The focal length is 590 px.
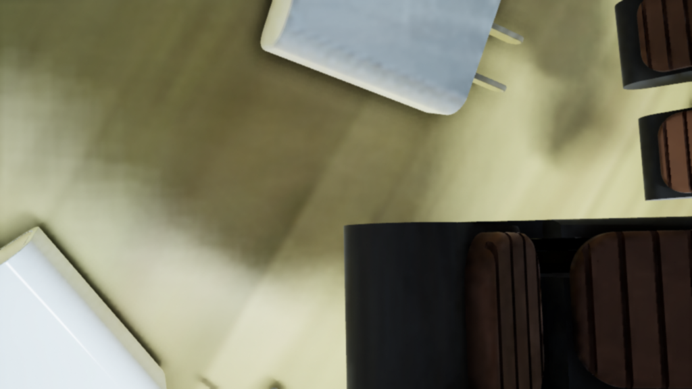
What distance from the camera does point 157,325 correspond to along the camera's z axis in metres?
0.14

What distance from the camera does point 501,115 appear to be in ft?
0.55

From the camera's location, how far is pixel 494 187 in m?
0.17

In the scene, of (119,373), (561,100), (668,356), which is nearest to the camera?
(668,356)

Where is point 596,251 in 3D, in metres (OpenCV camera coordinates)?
(0.029, 0.007, 0.068)

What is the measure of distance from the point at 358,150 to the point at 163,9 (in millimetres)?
58

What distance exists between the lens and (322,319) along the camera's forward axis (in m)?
0.16

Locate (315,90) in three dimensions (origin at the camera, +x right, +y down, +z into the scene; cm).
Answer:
(-0.7, -2.6, 14.8)

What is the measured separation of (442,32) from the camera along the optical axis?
0.13 m

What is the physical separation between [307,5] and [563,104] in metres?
0.09

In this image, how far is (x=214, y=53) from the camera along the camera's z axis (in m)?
0.14

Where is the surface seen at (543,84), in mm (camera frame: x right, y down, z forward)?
(57, -32, 170)

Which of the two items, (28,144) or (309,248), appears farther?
(309,248)

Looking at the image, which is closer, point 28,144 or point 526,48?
point 28,144

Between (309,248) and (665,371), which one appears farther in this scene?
(309,248)

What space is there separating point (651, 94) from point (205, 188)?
138 millimetres

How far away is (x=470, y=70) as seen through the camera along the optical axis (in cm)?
13.6

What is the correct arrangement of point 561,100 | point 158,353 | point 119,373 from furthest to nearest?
point 561,100, point 158,353, point 119,373

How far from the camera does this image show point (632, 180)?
0.19 metres

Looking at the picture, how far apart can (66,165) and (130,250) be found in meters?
0.02

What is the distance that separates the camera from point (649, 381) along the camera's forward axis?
6.6 cm

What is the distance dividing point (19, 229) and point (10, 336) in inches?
1.09

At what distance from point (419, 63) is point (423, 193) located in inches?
1.71
